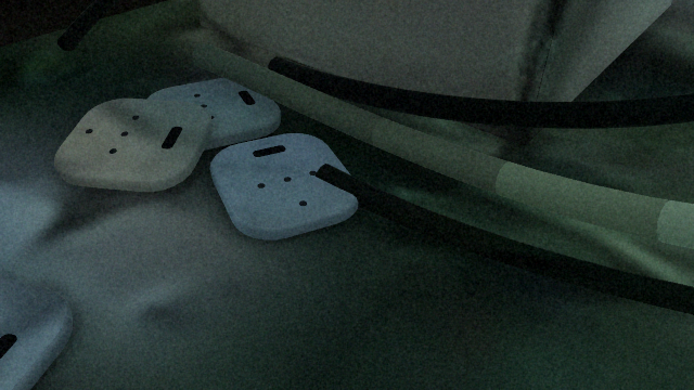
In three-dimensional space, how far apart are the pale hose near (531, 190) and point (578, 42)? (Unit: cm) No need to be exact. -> About 7 centimetres.
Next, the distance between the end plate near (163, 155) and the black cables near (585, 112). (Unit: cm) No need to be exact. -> About 10 centimetres.
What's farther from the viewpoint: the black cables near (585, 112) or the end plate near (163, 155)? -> The end plate.
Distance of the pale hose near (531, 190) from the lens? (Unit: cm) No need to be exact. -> About 12 centimetres.
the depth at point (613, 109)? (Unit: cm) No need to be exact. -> About 11 centimetres.
